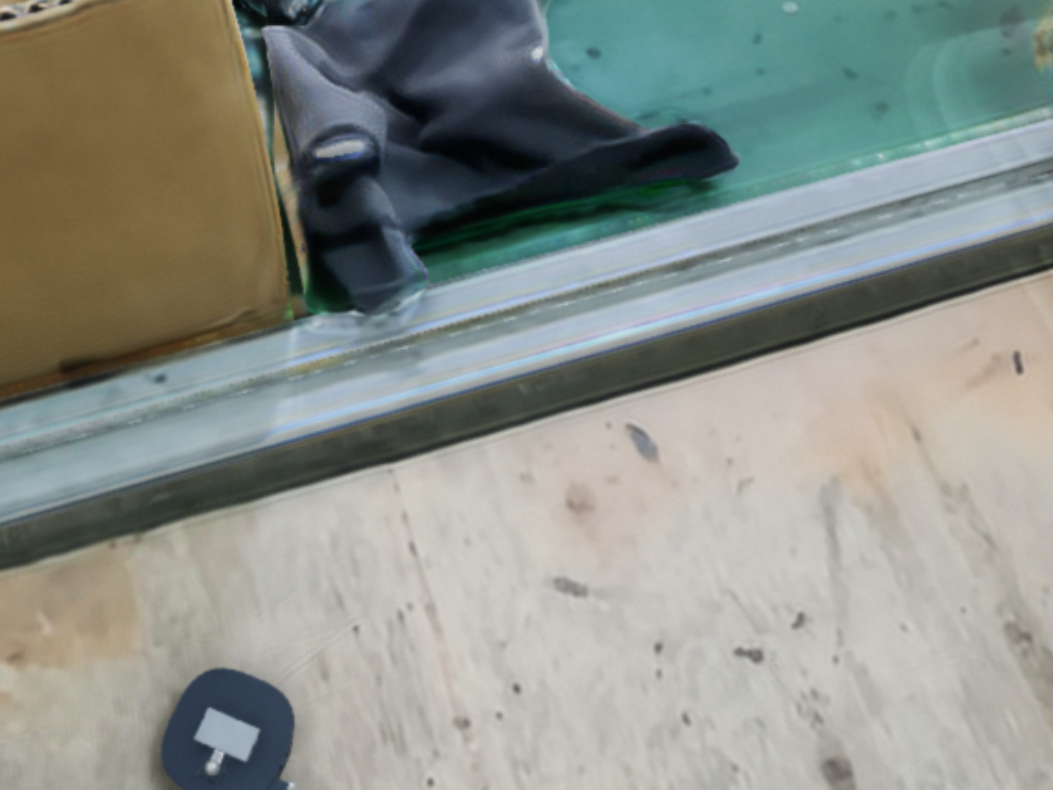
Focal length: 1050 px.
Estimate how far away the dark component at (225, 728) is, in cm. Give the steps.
Real size ≈ 3.6 cm
Edge pixels: (166, 728), (293, 728)
Size in the image = 293 - 166 = 127 px
Depth = focal length · real size / size in the image = 1050 · 3.6 / 127 = 29.8 cm
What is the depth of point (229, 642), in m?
0.333
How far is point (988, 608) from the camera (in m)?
0.335
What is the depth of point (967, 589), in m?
0.337
